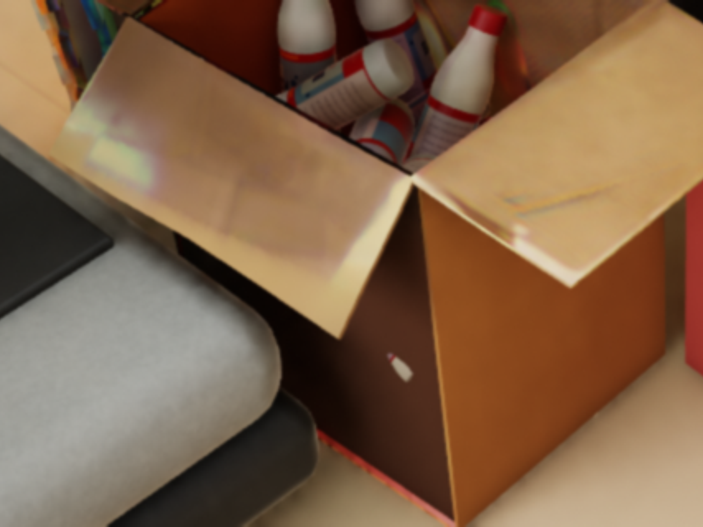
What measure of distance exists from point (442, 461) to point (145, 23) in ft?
1.141

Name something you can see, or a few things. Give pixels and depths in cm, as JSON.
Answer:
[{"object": "white bottle", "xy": [353, 96], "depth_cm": 150.3}]

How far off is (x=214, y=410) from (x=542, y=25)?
1.159 feet

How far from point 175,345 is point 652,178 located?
0.317 meters

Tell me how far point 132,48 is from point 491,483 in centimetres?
37.9

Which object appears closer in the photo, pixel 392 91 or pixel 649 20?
pixel 649 20

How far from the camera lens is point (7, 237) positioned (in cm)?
147.0

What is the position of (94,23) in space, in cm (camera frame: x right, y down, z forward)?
(-20.0, -18.6, 173.0)

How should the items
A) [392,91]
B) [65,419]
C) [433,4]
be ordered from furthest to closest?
[433,4] > [392,91] > [65,419]

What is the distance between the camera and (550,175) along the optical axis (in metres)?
1.300

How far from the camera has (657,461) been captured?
5.043ft

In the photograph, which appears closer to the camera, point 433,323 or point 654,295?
point 433,323

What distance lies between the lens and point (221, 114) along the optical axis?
1.383m

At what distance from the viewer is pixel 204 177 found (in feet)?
4.516

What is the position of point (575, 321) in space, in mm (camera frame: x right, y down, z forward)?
(151, 39, 1495)

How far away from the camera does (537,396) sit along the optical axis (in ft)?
4.926

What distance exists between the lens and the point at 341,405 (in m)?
1.539

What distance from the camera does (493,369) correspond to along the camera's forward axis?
1.446 meters
